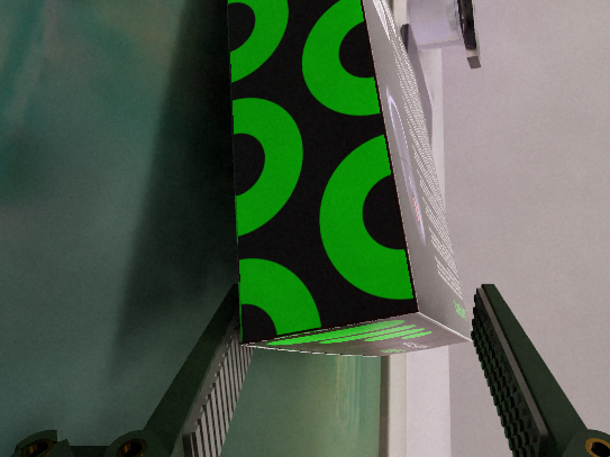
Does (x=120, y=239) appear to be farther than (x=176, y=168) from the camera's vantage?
No

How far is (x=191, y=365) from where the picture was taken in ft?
0.475

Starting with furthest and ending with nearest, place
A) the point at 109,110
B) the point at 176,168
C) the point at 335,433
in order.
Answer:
the point at 335,433 > the point at 176,168 > the point at 109,110

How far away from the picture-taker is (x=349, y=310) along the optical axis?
144 millimetres

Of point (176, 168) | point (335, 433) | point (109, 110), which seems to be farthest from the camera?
point (335, 433)

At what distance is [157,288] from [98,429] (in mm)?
46

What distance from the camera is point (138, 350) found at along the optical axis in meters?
0.175

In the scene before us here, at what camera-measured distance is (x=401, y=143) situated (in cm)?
18.1

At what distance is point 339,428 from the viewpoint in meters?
0.323

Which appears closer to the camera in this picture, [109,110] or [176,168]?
[109,110]

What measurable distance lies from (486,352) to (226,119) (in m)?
0.146

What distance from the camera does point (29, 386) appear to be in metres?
0.142

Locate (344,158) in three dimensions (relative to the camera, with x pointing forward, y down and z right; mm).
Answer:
(157, -23, 13)

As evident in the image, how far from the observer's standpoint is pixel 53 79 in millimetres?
148

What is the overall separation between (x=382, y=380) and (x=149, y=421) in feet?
0.985

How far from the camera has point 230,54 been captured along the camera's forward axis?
189 millimetres

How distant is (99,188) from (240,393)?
11.3cm

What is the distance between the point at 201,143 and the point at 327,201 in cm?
7.7

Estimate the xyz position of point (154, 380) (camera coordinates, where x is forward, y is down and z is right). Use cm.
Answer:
(18.1, 5.1, -5.0)

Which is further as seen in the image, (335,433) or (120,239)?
(335,433)

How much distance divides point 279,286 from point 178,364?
6.2 cm

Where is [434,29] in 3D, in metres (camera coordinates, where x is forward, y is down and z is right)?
(0.570, -0.245, 0.159)

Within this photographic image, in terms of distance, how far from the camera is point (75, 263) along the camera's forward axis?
154mm
